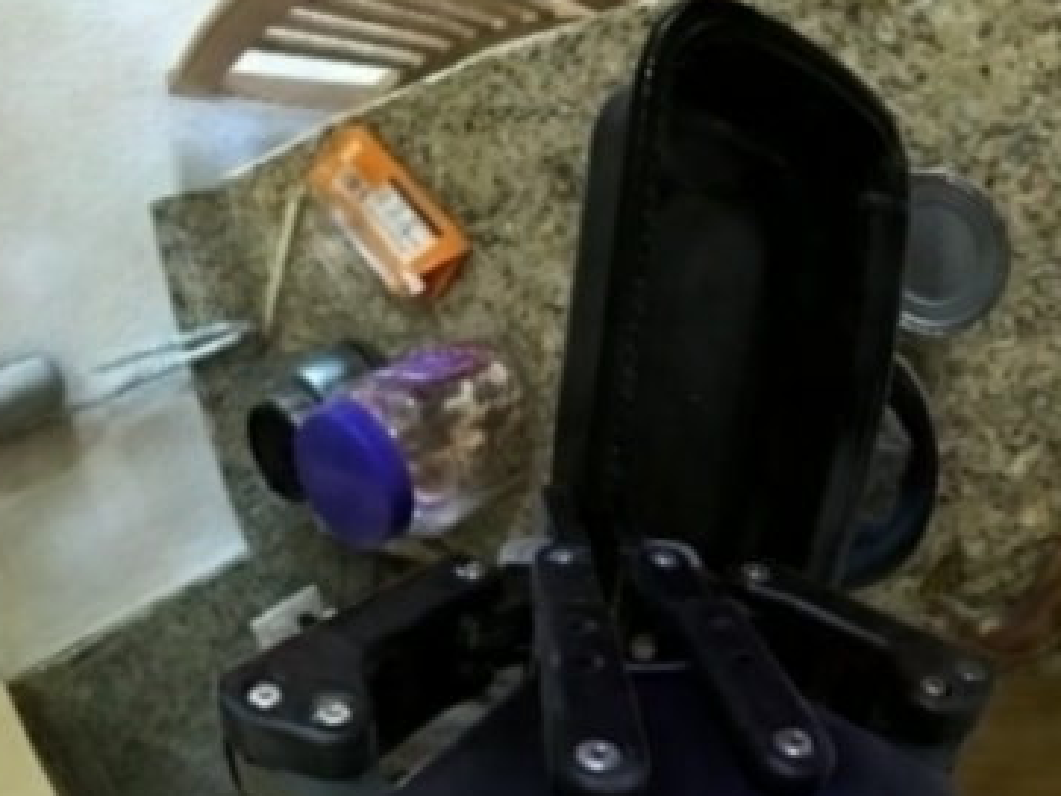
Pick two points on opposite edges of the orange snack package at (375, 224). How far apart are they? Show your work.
Actual span: about 7.7 cm
Opposite edges: (352, 245), (417, 188)
Apparent span = sqrt((417 - 352)^2 + (245 - 188)^2) = 86 px
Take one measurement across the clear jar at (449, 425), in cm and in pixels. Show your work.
Actual span: about 13.8 cm
Opposite edges: (407, 358), (494, 495)
Apparent span = sqrt((494 - 407)^2 + (495 - 358)^2) = 162 px
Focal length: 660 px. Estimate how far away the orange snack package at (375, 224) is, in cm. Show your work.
Depth = focal length * actual span / apparent span = 660 * 7.7 / 86 = 59.1 cm
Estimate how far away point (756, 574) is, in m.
0.117
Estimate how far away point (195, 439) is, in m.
0.763
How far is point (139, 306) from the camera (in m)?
0.700
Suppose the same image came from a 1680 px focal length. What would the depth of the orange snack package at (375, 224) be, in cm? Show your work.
Depth = focal length * actual span / apparent span = 1680 * 7.7 / 86 = 150.4 cm
